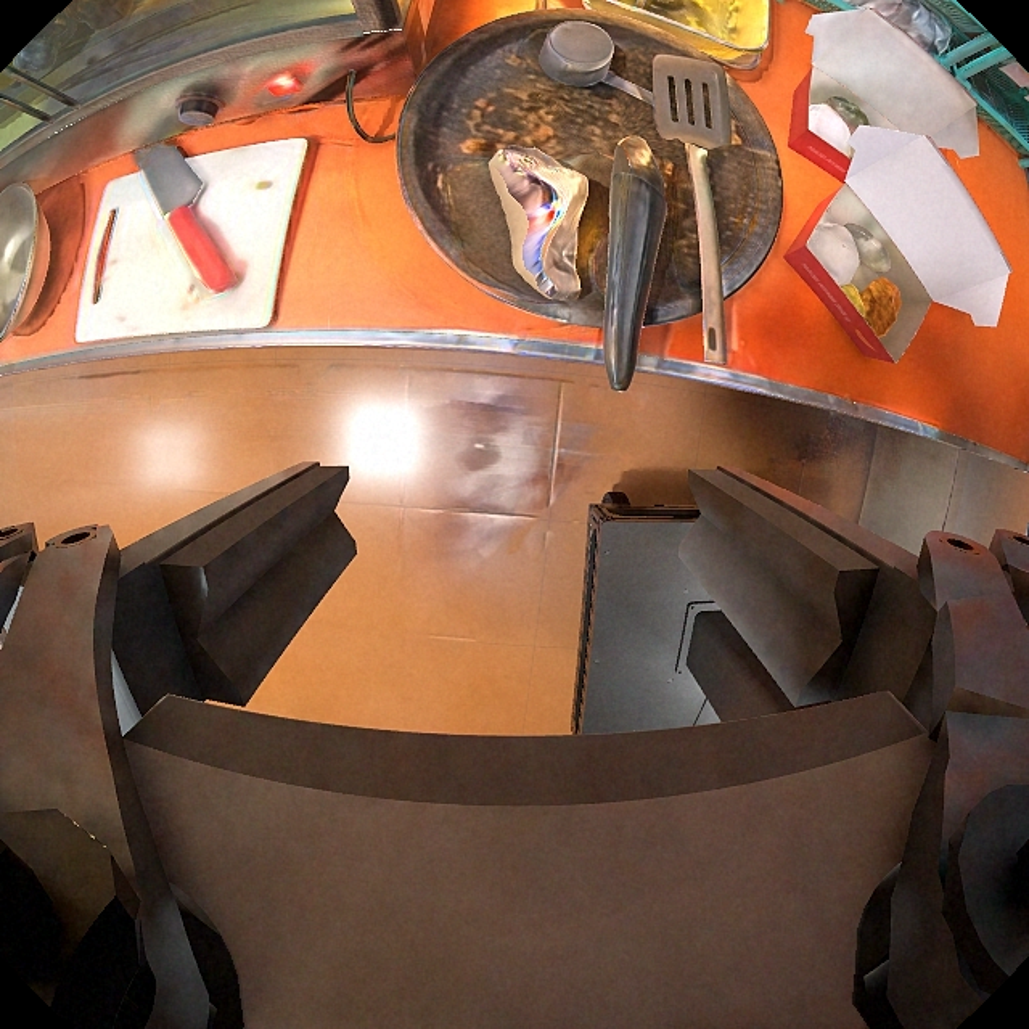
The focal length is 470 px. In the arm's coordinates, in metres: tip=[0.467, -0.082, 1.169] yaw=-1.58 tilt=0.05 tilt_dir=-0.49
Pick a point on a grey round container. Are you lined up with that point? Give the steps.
Grey round container: pixel (568, 61)
Spot straight below the gripper: (502, 399)
Gap right in the picture ≈ 0.049 m
Gap up in the picture ≈ 0.337 m
Picture right, in the arm's axes = (cos(yaw), sin(yaw)) = (cos(-1.58), sin(-1.58)) = (-0.009, -1.000)
Picture up, in the arm's axes = (-sin(yaw), cos(yaw)) = (1.000, -0.009)
Move = gap right · picture right + gap up · picture up = 0.049 · (-0.009, -1.000) + 0.337 · (1.000, -0.009) = (0.337, -0.052) m
Target = tip + move = (0.467, -0.082) + (0.337, -0.052) = (0.804, -0.134) m
Length of the move = √(0.337² + (-0.052)²) = 0.341 m
Lined up (within 0.02 m)? 0.341 ≥ 0.02, so no
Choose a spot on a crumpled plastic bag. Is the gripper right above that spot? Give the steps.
Crumpled plastic bag: pixel (536, 216)
Spot straight below the gripper: (502, 399)
Gap right in the picture ≈ 0.018 m
Gap up in the picture ≈ 0.151 m
Picture right, in the arm's axes = (cos(yaw), sin(yaw)) = (cos(-1.58), sin(-1.58)) = (-0.009, -1.000)
Picture up, in the arm's axes = (-sin(yaw), cos(yaw)) = (1.000, -0.009)
Move = gap right · picture right + gap up · picture up = 0.018 · (-0.009, -1.000) + 0.151 · (1.000, -0.009) = (0.151, -0.019) m
Target = tip + move = (0.467, -0.082) + (0.151, -0.019) = (0.618, -0.101) m
Length of the move = √(0.151² + (-0.019)²) = 0.152 m
Lined up (within 0.02 m)? 0.152 ≥ 0.02, so no
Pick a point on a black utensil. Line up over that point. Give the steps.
Black utensil: pixel (632, 214)
Spot straight below the gripper: (502, 399)
Gap right in the picture ≈ 0.088 m
Gap up in the picture ≈ 0.160 m
Picture right, in the arm's axes = (cos(yaw), sin(yaw)) = (cos(-1.58), sin(-1.58)) = (-0.009, -1.000)
Picture up, in the arm's axes = (-sin(yaw), cos(yaw)) = (1.000, -0.009)
Move = gap right · picture right + gap up · picture up = 0.088 · (-0.009, -1.000) + 0.160 · (1.000, -0.009) = (0.159, -0.089) m
Target = tip + move = (0.467, -0.082) + (0.159, -0.089) = (0.626, -0.171) m
Length of the move = √(0.159² + (-0.089)²) = 0.182 m
Already lined up (within 0.02 m)? 0.182 ≥ 0.02, so no
